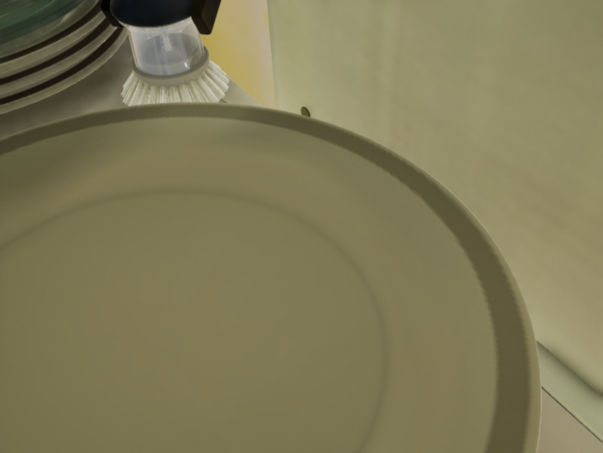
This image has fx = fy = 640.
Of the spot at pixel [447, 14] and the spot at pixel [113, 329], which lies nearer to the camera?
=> spot at pixel [113, 329]
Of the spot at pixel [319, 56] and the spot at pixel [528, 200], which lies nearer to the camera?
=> spot at pixel [528, 200]
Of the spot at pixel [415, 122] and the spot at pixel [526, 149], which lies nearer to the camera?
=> spot at pixel [526, 149]
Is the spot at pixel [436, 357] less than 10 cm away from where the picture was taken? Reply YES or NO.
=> NO
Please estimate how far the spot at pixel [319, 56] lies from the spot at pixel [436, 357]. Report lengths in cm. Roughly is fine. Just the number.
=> 22
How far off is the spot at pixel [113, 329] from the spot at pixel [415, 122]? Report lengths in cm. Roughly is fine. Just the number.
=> 18
